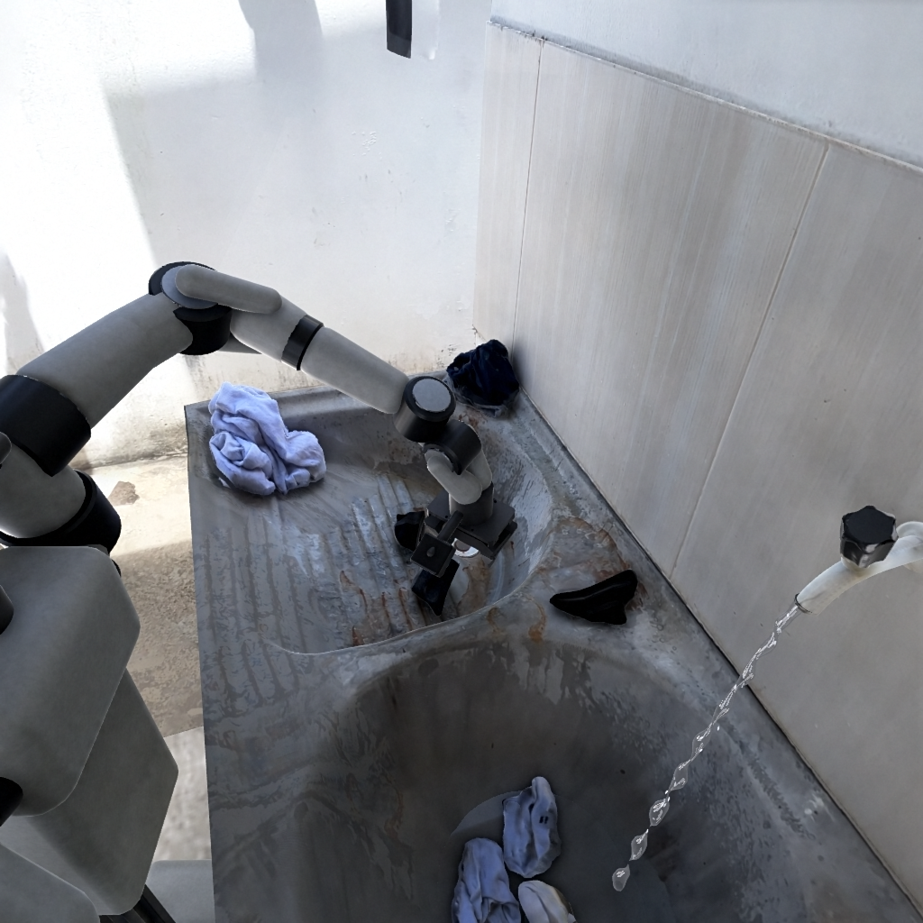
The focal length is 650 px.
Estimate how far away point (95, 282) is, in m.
2.19
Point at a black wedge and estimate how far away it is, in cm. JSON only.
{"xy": [584, 603], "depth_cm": 87.9}
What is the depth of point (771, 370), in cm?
63.4
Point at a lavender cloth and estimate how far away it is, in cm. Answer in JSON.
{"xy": [257, 465], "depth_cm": 105.5}
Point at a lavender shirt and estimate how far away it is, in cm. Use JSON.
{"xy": [256, 404], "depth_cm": 110.7}
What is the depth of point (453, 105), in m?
2.24
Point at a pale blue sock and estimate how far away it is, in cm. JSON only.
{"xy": [475, 903], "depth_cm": 77.1}
